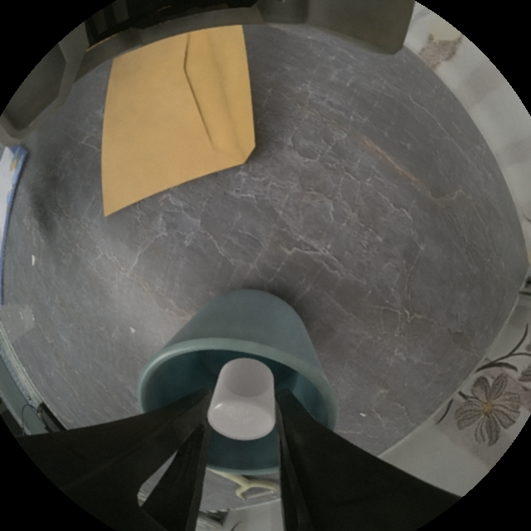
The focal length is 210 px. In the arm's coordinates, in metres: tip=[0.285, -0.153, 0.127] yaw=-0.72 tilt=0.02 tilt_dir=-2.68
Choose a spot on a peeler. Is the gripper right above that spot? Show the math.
Peeler: pixel (242, 489)
Going straight down, the gripper lands at: (252, 348)
Offset right in the picture: about -0.017 m
Offset up in the picture: about -0.204 m
Picture right, in the arm's axes = (cos(yaw), sin(yaw)) = (cos(-0.72), sin(-0.72)) = (0.752, -0.659)
Picture up, in the arm's axes = (-sin(yaw), cos(yaw)) = (0.659, 0.752)
Move = offset right * picture right + offset up * picture up = -0.017 * (0.752, -0.659) + (-0.204) * (0.659, 0.752) = (-0.147, -0.142) m
Goal = tip + move = (0.285, -0.153) + (-0.147, -0.142) = (0.138, -0.295) m
Length of the move = sqrt((-0.147)^2 + (-0.142)^2) = 0.204 m
Lined up (within 0.02 m)? 0.204 >= 0.02, so no
